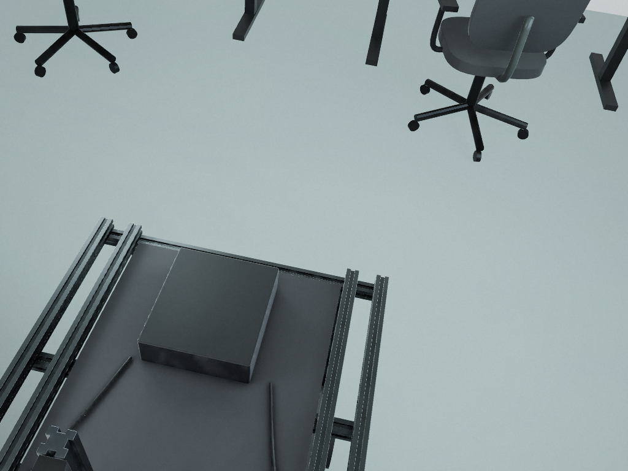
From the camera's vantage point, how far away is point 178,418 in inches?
45.47

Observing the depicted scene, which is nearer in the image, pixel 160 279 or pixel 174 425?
pixel 174 425

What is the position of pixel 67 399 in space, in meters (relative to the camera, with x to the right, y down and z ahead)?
(-0.476, 0.317, 1.157)

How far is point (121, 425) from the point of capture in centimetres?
113.3

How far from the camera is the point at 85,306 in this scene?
4.185 ft

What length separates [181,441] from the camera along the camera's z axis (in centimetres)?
112.5

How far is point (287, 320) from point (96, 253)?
18.79 inches

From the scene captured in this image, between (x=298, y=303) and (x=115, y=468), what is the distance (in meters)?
0.509

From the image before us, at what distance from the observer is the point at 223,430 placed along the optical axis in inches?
45.22

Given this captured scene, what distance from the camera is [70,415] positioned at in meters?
1.137

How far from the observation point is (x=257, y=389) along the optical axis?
3.982 ft

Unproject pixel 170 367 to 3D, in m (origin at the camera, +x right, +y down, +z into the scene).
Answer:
(-0.294, 0.270, 1.228)

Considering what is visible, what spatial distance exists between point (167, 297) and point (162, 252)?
198 millimetres

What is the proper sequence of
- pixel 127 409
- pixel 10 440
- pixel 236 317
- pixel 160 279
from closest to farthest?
pixel 10 440 → pixel 127 409 → pixel 236 317 → pixel 160 279

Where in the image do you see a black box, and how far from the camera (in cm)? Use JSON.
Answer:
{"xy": [206, 316], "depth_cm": 123.8}

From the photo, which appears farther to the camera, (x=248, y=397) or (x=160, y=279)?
(x=160, y=279)

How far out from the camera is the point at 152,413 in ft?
3.793

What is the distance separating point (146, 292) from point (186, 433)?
13.84 inches
